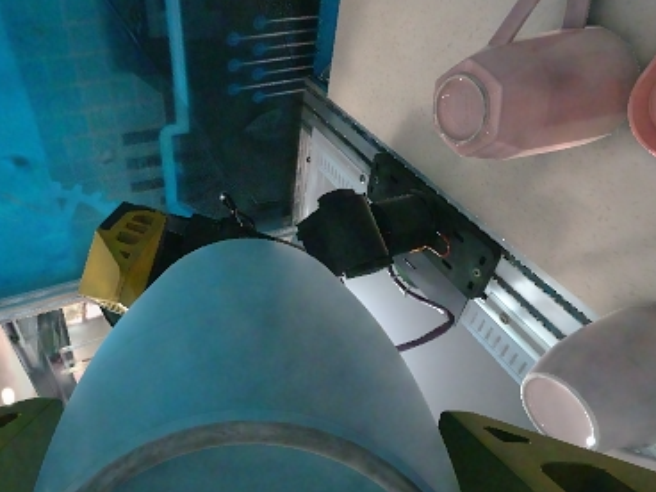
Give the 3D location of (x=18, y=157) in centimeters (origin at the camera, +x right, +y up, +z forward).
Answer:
(-41.9, 11.9, 55.2)

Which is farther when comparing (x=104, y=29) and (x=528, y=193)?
(x=104, y=29)

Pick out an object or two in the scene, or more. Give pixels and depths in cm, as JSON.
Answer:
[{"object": "pale pink mug", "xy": [614, 403], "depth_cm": 30.7}]

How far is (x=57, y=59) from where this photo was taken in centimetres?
50.4

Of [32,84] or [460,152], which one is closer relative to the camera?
[460,152]

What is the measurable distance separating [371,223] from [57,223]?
49.3cm

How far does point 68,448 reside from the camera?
0.057 metres

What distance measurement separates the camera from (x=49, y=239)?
0.653 metres

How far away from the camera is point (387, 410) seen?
6.4 cm

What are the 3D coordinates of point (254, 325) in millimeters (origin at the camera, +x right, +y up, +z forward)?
(-12, -12, 70)

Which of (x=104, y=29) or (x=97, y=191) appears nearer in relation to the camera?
(x=104, y=29)

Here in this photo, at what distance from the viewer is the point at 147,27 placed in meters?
0.536

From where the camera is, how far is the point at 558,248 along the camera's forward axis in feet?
1.365

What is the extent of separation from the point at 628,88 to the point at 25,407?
37.5cm

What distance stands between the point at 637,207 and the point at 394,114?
10.58 inches

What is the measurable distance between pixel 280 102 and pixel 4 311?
55.5 centimetres

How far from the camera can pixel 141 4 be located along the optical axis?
51.6 cm

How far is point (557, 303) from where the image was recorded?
1.424ft
